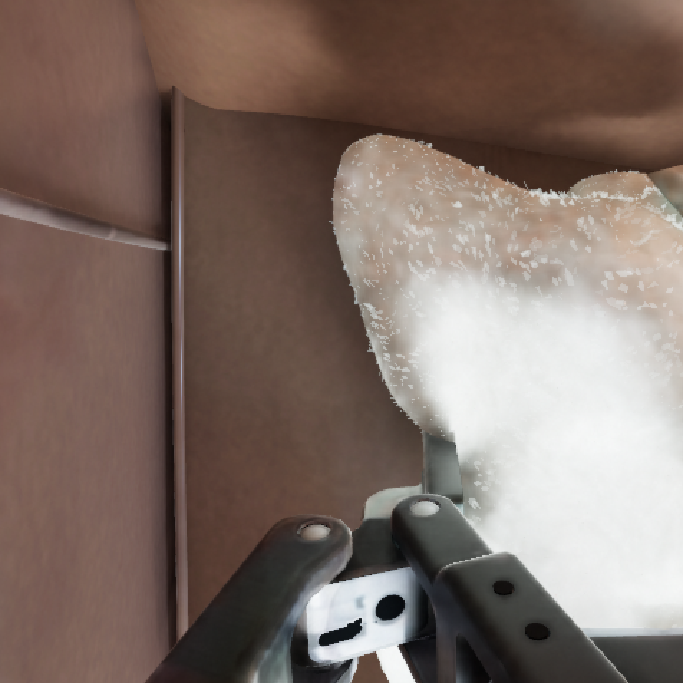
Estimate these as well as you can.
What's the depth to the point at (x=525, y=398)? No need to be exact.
Approx. 13 centimetres
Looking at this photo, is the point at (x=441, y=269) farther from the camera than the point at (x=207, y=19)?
No
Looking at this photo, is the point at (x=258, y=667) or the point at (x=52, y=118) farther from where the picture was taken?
The point at (x=52, y=118)
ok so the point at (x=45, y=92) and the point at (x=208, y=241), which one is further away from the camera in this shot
The point at (x=208, y=241)
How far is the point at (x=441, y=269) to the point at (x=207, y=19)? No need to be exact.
Approx. 11 centimetres
